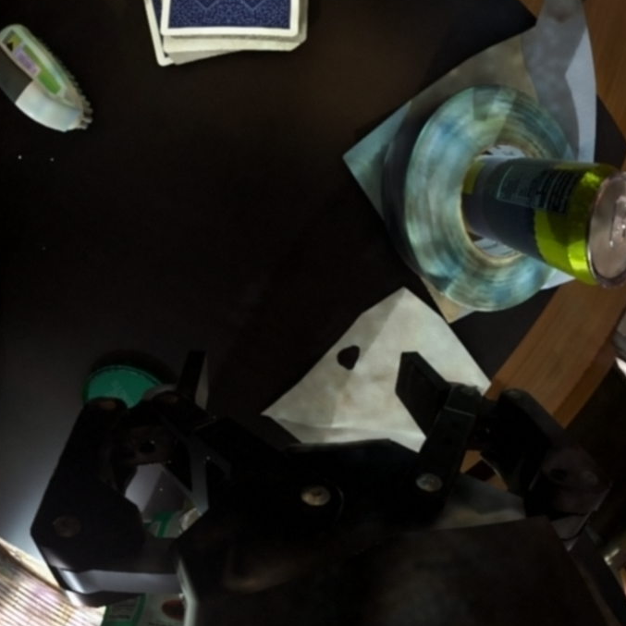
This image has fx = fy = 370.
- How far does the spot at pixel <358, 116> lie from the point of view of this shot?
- approx. 9.1in
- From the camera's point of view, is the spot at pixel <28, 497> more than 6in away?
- yes
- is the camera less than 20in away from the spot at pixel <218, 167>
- yes
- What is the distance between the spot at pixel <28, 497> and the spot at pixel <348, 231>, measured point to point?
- approx. 19.5in
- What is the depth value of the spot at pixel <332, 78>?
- approx. 8.6in
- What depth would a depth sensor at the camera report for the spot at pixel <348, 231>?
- approx. 10.3in
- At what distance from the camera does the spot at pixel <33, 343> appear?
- approx. 10.2in
